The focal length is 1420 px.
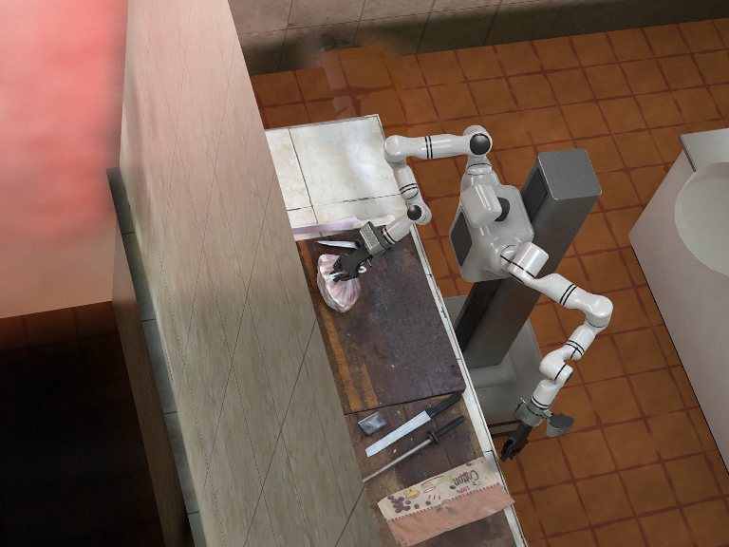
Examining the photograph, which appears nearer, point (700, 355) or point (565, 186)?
point (565, 186)

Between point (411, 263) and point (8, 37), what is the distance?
1456 mm

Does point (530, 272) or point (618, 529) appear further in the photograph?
point (618, 529)

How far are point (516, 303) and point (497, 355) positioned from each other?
15.77 inches

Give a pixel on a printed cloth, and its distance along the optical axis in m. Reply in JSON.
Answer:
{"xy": [459, 484], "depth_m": 4.211}

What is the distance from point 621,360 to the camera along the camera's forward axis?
18.500ft

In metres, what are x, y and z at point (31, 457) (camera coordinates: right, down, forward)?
(-1.175, 0.649, 4.998)

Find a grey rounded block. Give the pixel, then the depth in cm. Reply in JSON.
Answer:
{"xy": [366, 425], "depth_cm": 423.4}

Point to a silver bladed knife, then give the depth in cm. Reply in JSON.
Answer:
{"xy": [426, 412], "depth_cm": 430.3}

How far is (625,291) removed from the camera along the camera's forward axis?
5810 millimetres

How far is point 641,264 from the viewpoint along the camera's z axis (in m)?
5.787

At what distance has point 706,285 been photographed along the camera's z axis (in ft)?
17.465

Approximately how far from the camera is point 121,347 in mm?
5275

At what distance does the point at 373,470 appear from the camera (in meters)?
4.187

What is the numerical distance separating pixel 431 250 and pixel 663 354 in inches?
40.31

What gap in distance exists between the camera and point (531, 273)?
13.431 feet

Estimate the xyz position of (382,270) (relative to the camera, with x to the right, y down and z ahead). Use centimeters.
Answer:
(5.6, -1.1, 454.2)

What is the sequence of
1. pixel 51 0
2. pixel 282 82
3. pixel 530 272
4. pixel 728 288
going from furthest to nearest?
1. pixel 282 82
2. pixel 728 288
3. pixel 530 272
4. pixel 51 0

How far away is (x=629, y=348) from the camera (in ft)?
18.612

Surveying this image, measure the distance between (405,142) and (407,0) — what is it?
5.821 feet

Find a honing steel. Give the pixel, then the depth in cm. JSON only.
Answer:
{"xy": [445, 429], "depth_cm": 425.6}
